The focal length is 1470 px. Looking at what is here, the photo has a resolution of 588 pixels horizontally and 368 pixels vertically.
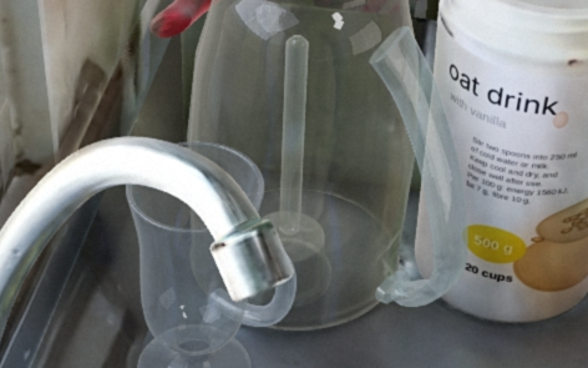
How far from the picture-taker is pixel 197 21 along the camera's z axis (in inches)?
31.98

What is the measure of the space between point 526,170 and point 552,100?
44 millimetres

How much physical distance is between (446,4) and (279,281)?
0.279 meters

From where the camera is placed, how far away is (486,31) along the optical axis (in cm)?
68.0

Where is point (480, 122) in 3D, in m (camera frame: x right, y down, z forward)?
(0.089, -0.029, 0.708)

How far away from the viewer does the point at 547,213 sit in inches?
28.87

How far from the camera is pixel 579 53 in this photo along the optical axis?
67.2 cm

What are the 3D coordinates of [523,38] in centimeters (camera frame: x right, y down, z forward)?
(10.3, -6.5, 67.0)

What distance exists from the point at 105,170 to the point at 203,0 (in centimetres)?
23.3

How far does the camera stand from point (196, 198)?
1.555 ft

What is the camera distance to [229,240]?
1.528 feet

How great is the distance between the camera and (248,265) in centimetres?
46.5

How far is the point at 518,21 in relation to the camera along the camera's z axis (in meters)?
0.666

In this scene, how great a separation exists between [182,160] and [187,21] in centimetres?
23.2
